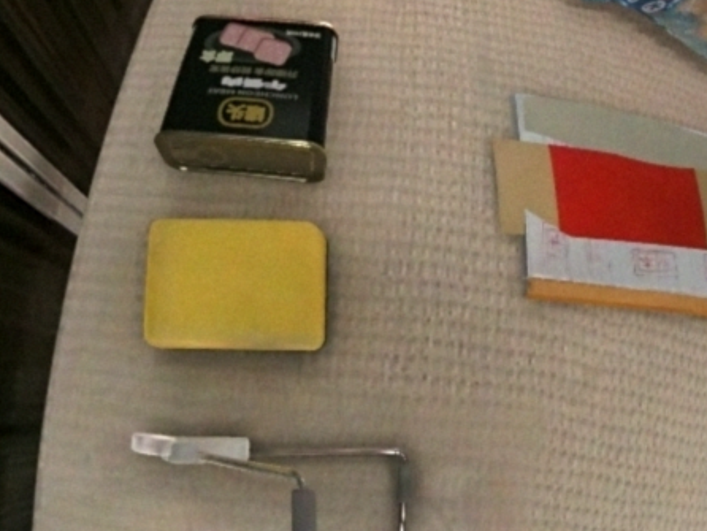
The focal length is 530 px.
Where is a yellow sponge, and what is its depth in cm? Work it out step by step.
Location: (270, 281)
Endpoints: (146, 283), (328, 286)
Span in pixels = sqrt((328 - 146)**2 + (286 - 283)**2) = 182 px
True span ~ 9.7 cm
Distance = focal length * true span / span in pixels = 530 * 9.7 / 182 = 28.2 cm
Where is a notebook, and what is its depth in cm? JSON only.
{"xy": [580, 270], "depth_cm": 29.6}
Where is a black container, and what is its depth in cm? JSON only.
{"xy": [224, 106], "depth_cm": 26.5}
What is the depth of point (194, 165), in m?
0.304
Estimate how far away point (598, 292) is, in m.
0.293
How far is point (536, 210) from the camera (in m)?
0.301
